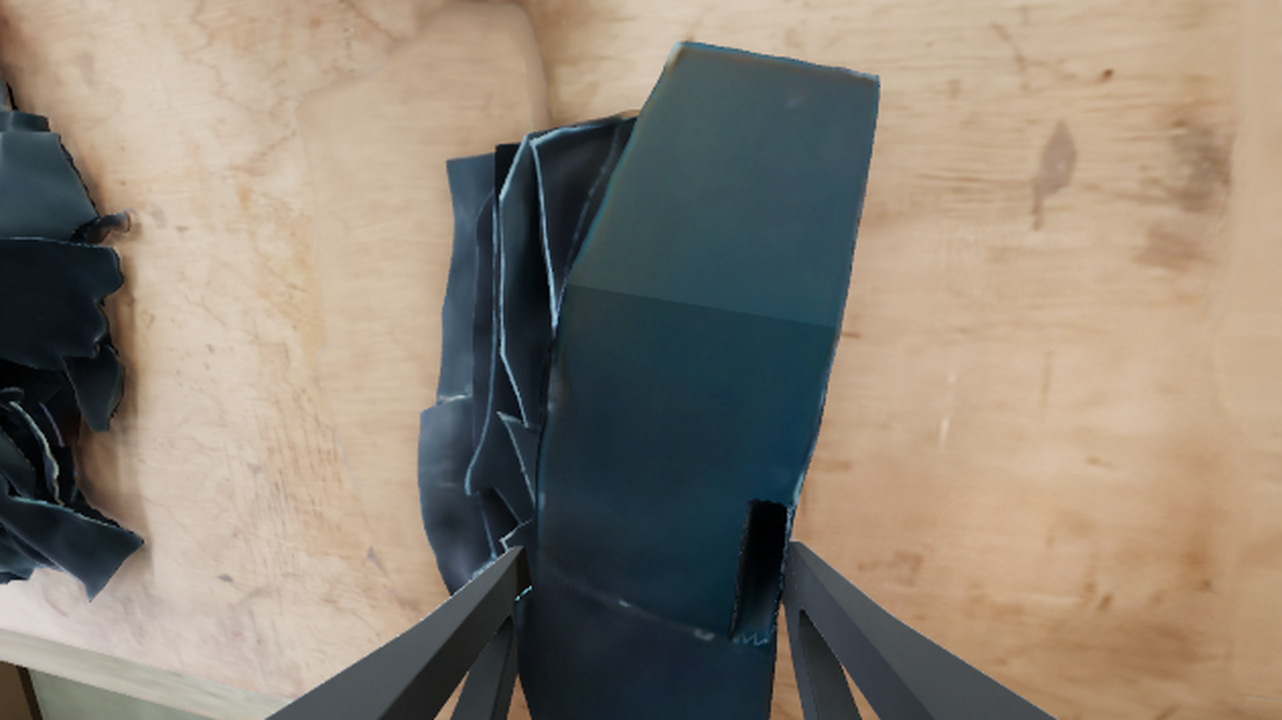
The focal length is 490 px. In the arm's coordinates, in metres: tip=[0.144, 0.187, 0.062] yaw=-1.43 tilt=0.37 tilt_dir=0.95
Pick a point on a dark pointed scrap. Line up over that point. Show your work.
Dark pointed scrap: pixel (96, 560)
Spot straight below the gripper: (700, 484)
Offset right in the image ≈ -0.329 m
Offset up in the image ≈ -0.079 m
Image right, in the arm's axes = (cos(yaw), sin(yaw)) = (cos(-1.43), sin(-1.43)) = (0.140, -0.990)
Image up, in the arm's axes = (-sin(yaw), cos(yaw)) = (0.990, 0.140)
Move = offset right * image right + offset up * image up = -0.329 * (0.140, -0.990) + (-0.079) * (0.990, 0.140) = (-0.124, 0.315) m
Target = tip + move = (0.144, 0.187) + (-0.124, 0.315) = (0.020, 0.502) m
Length of the move = sqrt((-0.124)^2 + 0.315^2) = 0.339 m
Already lined up (within 0.02 m)? 0.339 >= 0.02, so no
